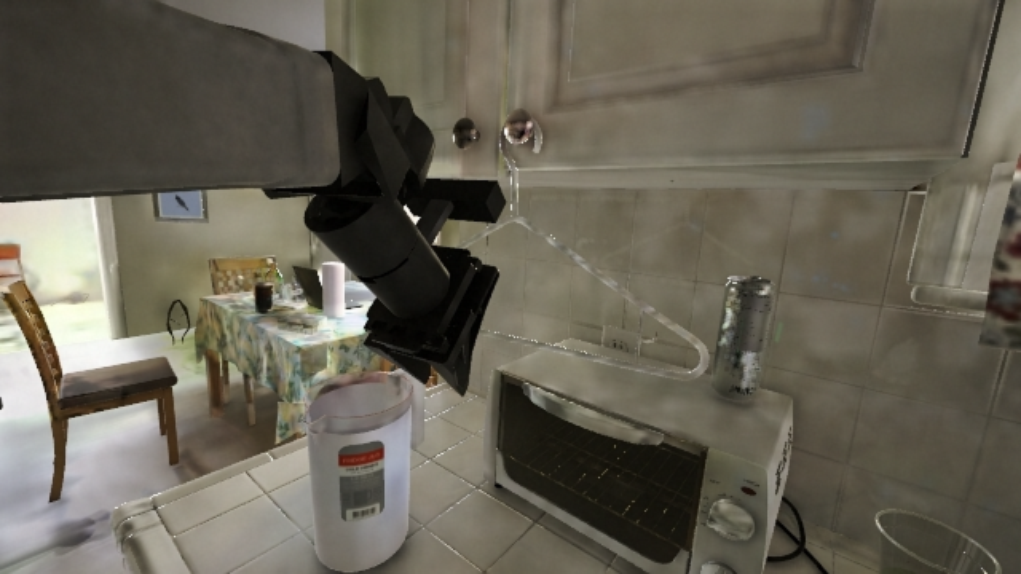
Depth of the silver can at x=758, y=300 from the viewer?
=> ~51 cm.
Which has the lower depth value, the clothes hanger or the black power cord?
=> The clothes hanger.
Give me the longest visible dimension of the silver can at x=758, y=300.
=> ~17 cm.
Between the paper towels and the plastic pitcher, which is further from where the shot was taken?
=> The paper towels.
